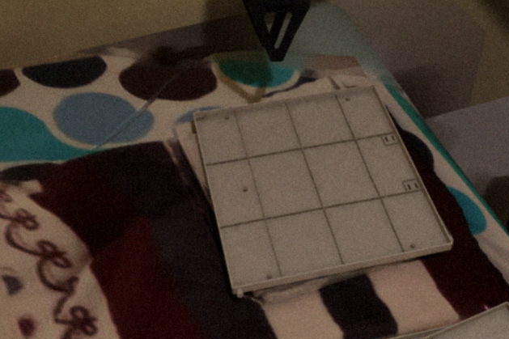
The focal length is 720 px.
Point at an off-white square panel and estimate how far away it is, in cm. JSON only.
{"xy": [337, 180], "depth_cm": 84.7}
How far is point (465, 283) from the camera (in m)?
0.783
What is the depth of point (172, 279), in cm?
77.3
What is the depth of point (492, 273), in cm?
81.4
